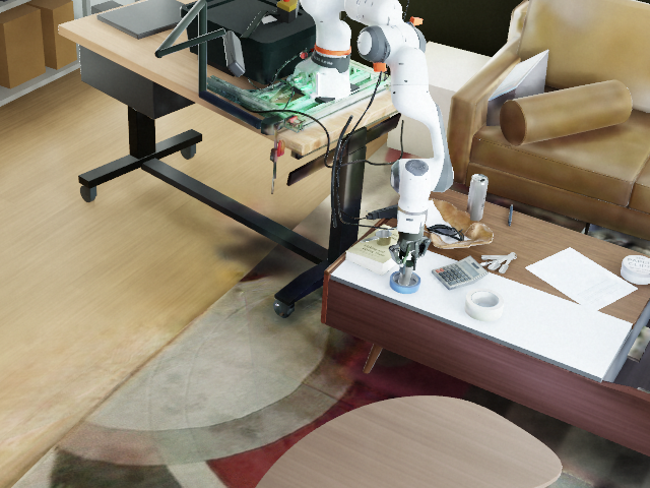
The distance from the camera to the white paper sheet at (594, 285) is 3.4 m.
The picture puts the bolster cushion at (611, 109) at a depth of 4.1 m.
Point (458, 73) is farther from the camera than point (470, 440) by 2.2 m.
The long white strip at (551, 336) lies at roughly 3.1 m from the camera.
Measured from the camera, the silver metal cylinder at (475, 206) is 3.6 m away.
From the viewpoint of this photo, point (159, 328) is 3.7 m away.
